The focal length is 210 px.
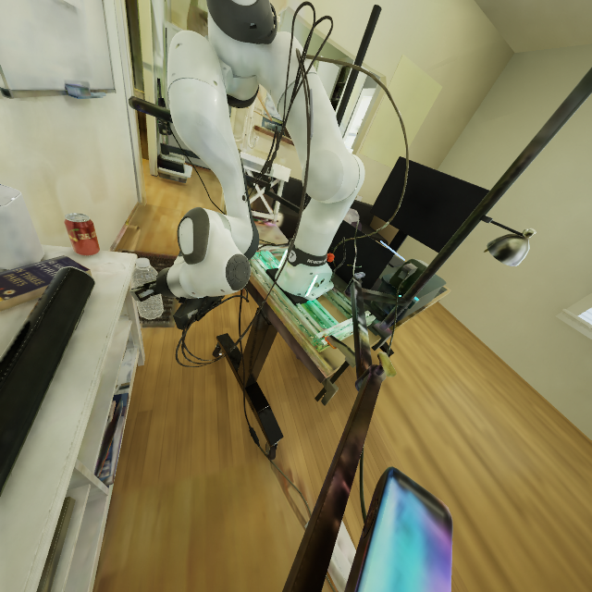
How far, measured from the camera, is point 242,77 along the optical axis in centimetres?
44.4

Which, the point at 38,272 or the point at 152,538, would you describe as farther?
the point at 152,538

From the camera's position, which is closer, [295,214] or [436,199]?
[436,199]

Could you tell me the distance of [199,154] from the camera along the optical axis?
442mm

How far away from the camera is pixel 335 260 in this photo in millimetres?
940

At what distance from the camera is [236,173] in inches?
18.49

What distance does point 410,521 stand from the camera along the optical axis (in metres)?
0.10

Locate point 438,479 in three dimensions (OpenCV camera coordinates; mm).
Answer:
(809, 1040, 1180)

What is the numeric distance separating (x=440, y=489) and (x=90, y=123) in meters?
2.93

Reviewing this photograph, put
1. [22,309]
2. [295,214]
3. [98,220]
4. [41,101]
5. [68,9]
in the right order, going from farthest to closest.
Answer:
1. [295,214]
2. [98,220]
3. [68,9]
4. [41,101]
5. [22,309]

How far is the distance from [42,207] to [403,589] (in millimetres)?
1493

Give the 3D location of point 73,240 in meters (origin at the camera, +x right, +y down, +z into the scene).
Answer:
(-0.692, -0.171, 0.648)

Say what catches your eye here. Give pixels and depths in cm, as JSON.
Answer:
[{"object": "red soda can", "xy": [80, 229], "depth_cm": 63.2}, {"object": "black soundbar", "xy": [37, 340], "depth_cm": 40.1}]

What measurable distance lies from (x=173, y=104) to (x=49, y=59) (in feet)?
3.79

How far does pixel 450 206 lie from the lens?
1.03 metres

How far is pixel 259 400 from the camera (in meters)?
1.00

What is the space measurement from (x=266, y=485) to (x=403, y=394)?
3.731 ft

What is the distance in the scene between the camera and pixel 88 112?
1.23 m
